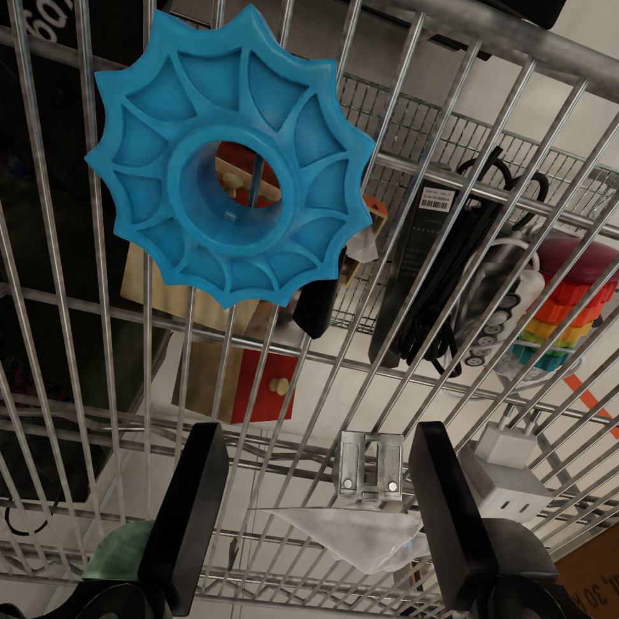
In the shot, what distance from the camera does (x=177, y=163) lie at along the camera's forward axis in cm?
9.0

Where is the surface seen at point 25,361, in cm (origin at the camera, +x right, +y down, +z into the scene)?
(-24.9, 4.6, 29.8)

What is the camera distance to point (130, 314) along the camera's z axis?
170 millimetres

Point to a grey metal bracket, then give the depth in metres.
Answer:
[388, 466], 0.203 metres

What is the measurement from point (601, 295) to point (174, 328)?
0.658 meters

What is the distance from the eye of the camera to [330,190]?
0.099 metres

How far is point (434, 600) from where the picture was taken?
0.379 m

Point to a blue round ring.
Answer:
(156, 144)

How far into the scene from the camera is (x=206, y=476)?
84mm

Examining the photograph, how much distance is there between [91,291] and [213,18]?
0.369 meters

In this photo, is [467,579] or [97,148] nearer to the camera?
[467,579]

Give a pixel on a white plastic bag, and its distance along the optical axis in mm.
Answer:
[355, 542], 200 mm

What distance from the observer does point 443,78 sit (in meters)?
0.680

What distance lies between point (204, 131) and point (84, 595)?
4.04 inches

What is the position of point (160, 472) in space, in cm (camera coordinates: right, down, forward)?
(-48.6, 53.1, 109.1)

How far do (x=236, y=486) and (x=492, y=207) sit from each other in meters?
1.086

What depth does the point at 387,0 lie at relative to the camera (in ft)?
0.362

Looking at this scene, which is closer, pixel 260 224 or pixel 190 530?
pixel 190 530

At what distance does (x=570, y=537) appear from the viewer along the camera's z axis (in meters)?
0.287

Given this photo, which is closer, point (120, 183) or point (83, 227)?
point (120, 183)
